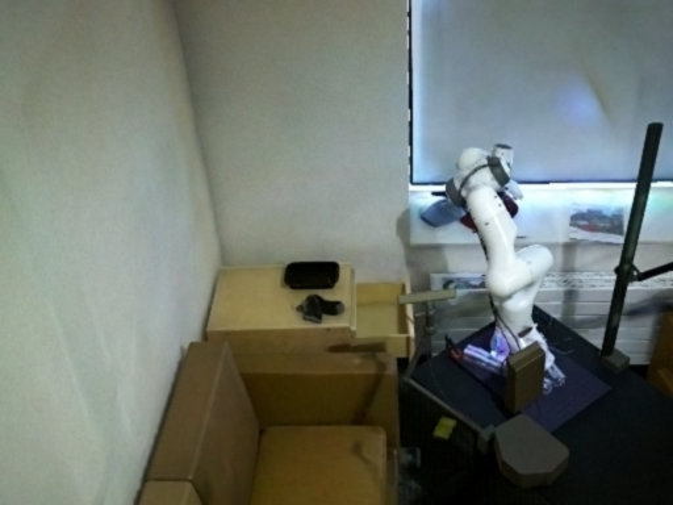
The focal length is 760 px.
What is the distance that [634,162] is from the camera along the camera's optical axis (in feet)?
11.00

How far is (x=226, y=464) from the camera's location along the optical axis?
2.48 metres

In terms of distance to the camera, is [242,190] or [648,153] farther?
[242,190]

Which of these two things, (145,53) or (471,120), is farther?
(471,120)

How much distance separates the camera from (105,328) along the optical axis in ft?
6.76

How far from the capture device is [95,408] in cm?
198.7

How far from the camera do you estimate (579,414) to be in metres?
2.47

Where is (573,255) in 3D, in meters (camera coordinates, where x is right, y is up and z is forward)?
(1.002, -0.014, 3.208)

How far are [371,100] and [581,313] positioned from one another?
1296 millimetres

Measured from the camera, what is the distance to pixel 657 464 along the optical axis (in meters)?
2.31

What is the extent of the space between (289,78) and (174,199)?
0.62 metres

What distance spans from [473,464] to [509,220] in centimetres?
122.0

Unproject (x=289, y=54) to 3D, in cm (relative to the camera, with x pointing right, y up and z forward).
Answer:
(-16.9, 71.8, 275.4)

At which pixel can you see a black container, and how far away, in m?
[316,280], 3.122 m

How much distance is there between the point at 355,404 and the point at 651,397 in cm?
103.4

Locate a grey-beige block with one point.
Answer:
[522,453]

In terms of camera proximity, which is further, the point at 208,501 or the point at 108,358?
the point at 208,501

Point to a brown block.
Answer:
(522, 393)

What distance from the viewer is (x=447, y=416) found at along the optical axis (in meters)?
3.45

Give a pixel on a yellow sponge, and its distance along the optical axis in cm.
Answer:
(448, 424), 338.9 cm

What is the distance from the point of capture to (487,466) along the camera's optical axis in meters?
3.12

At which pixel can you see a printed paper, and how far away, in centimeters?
(592, 218), 326.1 centimeters
